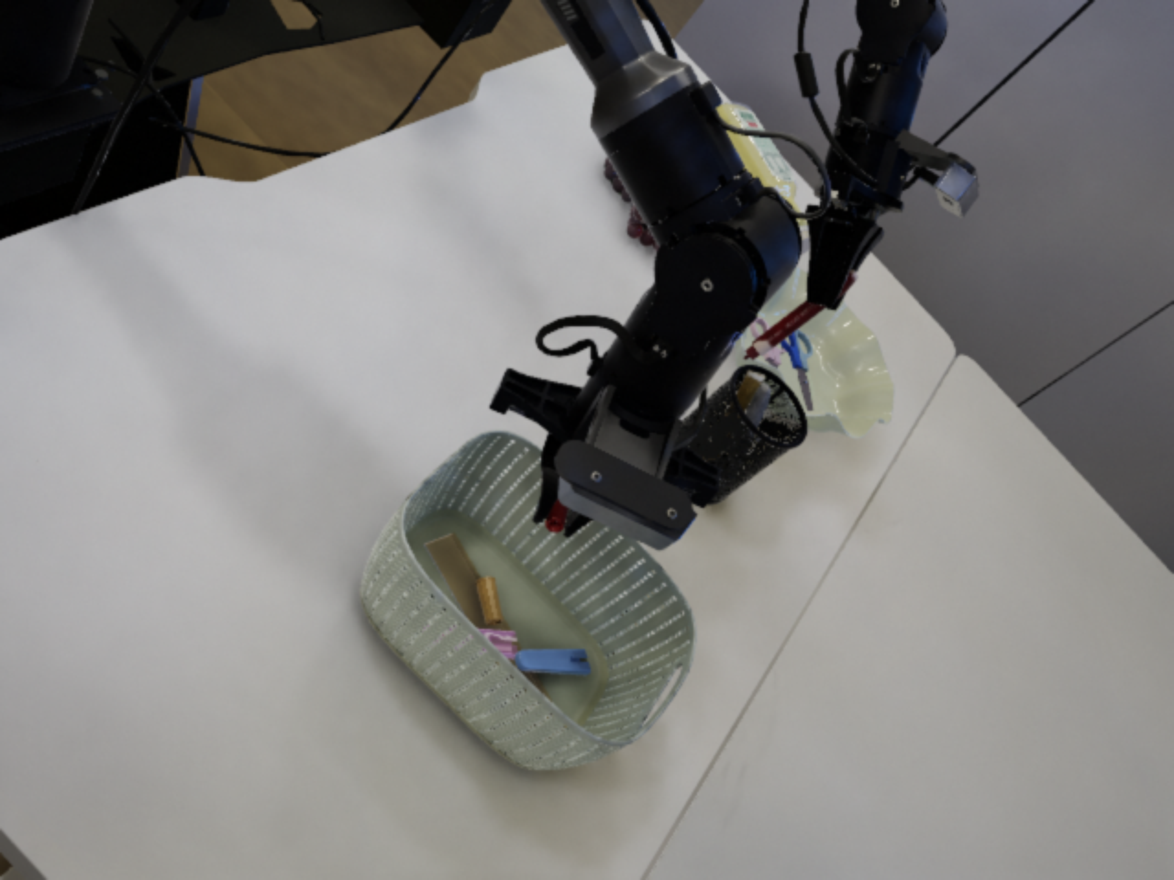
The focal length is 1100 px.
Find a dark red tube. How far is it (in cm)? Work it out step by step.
Position in the image: (806, 308)
Edges: (743, 359), (815, 304)
Size in pixels = sqrt((815 - 743)^2 + (359 - 304)^2) = 91 px
Physical size ≈ 7.2 cm
Distance from the camera = focal length * physical size / size in pixels = 1100 * 7.2 / 91 = 87.0 cm
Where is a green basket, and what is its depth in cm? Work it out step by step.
Position in the image: (400, 604)
Edges: (409, 495), (650, 727)
Size in pixels = sqrt((650 - 409)^2 + (727 - 495)^2) = 335 px
Physical size ≈ 22.1 cm
Distance from the camera = focal length * physical size / size in pixels = 1100 * 22.1 / 335 = 72.6 cm
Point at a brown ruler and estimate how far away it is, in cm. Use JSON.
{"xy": [459, 583], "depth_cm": 77.2}
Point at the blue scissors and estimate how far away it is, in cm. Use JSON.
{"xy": [802, 363], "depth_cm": 116.3}
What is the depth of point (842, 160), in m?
0.843
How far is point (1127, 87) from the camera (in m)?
1.511
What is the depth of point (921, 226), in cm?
173.3
